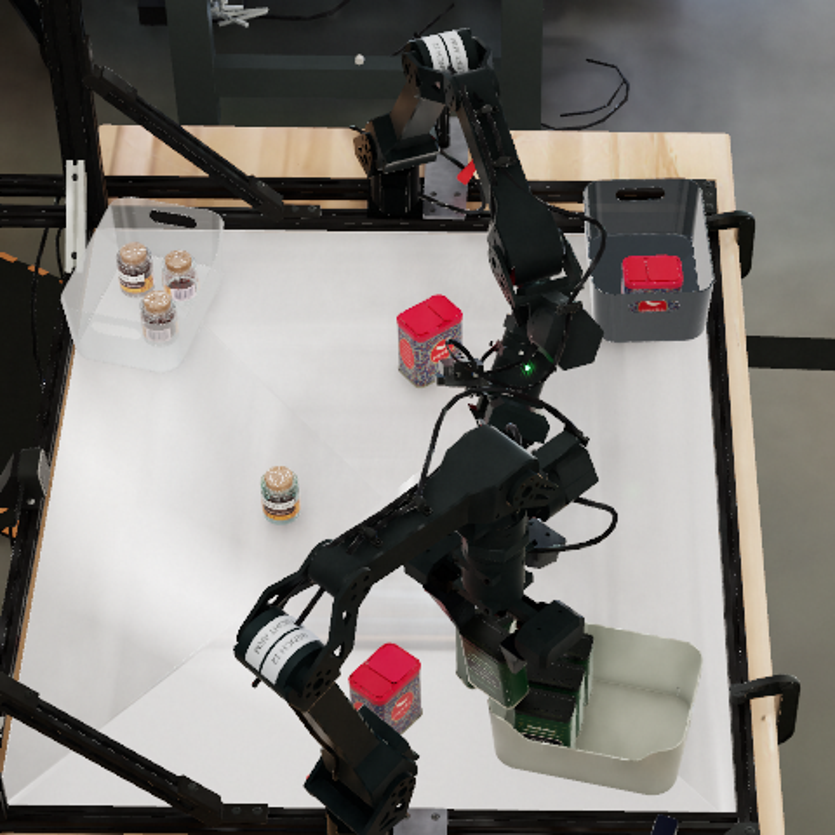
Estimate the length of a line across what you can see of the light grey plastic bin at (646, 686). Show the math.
Actual size ≈ 15.5 cm
Edge pixels: (575, 780), (606, 626)
Apparent size = √((606 − 575)² + (780 − 626)²) = 157 px
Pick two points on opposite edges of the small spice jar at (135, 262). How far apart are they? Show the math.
Actual size ≈ 6.4 cm
Edge pixels: (135, 242), (135, 297)
Apparent size = 297 − 242 = 55 px
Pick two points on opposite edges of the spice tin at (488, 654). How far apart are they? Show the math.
Actual size ≈ 9.8 cm
Edge pixels: (472, 617), (511, 707)
Apparent size = √((511 − 472)² + (707 − 617)²) = 98 px
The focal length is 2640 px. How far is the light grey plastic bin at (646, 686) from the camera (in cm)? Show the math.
Depth = focal length × actual size / apparent size = 2640 × 15.5 / 157 = 260.6 cm
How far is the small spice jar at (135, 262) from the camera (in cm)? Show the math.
Depth = focal length × actual size / apparent size = 2640 × 6.4 / 55 = 307.2 cm
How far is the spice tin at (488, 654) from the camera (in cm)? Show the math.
Depth = focal length × actual size / apparent size = 2640 × 9.8 / 98 = 264.0 cm
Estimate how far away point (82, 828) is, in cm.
251.8
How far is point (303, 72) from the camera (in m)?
4.264
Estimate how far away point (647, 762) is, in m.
2.514
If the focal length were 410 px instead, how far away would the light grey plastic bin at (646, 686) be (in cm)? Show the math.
Depth = focal length × actual size / apparent size = 410 × 15.5 / 157 = 40.5 cm
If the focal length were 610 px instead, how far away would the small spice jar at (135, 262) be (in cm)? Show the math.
Depth = focal length × actual size / apparent size = 610 × 6.4 / 55 = 71.0 cm
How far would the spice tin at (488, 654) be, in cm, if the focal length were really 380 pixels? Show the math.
Depth = focal length × actual size / apparent size = 380 × 9.8 / 98 = 38.0 cm
